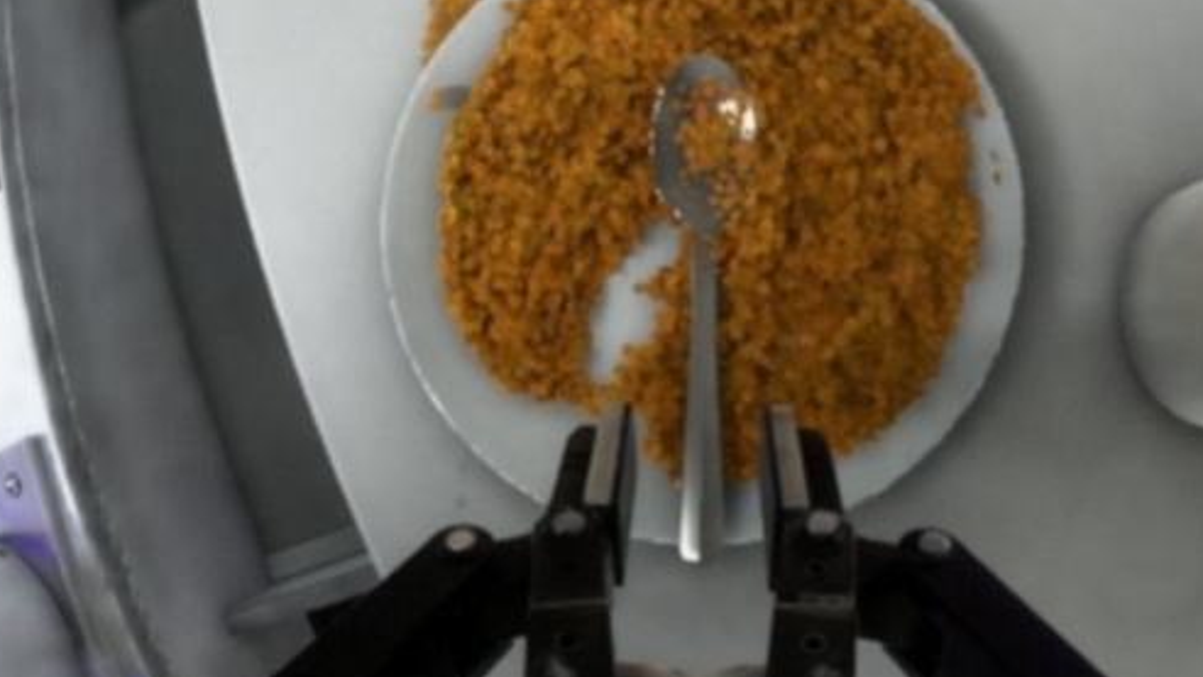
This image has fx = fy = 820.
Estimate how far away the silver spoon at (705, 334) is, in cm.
23.3
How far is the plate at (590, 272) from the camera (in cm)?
24.1
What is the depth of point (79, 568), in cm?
38.2
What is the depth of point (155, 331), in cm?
41.8
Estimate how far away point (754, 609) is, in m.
0.233
